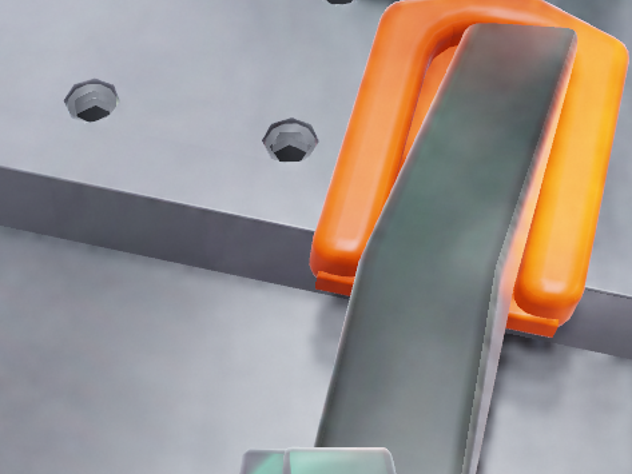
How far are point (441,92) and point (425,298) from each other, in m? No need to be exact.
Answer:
Approximately 0.04 metres.
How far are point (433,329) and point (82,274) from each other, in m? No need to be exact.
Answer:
Approximately 0.07 metres.
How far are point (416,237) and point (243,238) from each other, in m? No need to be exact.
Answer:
Approximately 0.04 metres.
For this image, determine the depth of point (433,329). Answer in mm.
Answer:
136 millimetres or so.
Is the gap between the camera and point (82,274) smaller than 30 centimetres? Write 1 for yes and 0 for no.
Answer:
1
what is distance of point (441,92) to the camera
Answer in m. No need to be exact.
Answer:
0.17 metres.
